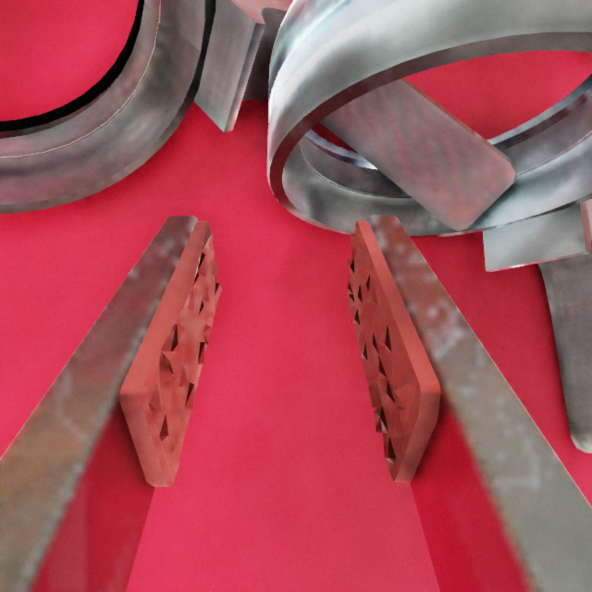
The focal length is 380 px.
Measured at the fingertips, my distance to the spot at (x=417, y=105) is 5.4 cm.
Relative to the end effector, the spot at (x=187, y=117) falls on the left.
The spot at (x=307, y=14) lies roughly 3.9 cm from the fingertips.
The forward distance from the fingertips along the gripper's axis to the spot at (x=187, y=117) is 5.0 cm.
